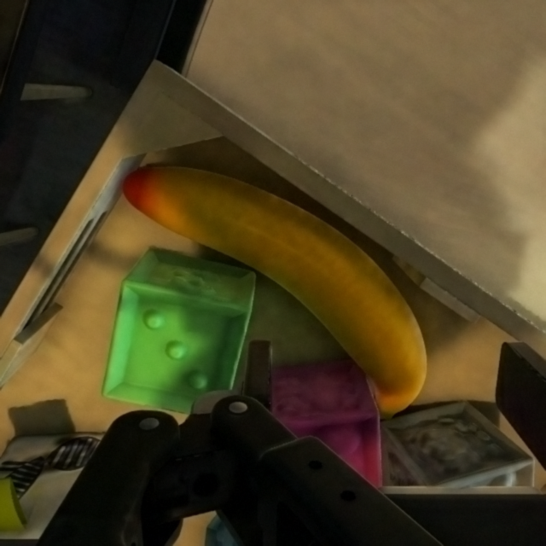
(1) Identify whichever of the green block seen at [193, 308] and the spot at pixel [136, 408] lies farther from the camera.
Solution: The more distant is the spot at pixel [136, 408].
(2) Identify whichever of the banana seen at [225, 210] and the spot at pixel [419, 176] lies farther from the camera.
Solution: The more distant is the spot at pixel [419, 176].
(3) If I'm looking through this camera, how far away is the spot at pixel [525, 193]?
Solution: The camera is 27.1 centimeters from the spot at pixel [525, 193].
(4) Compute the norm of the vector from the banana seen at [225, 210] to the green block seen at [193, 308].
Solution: I'd say 4.3 centimeters.
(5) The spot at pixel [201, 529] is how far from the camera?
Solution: Depth: 31.4 centimeters.
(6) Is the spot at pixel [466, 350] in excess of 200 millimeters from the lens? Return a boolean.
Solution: true
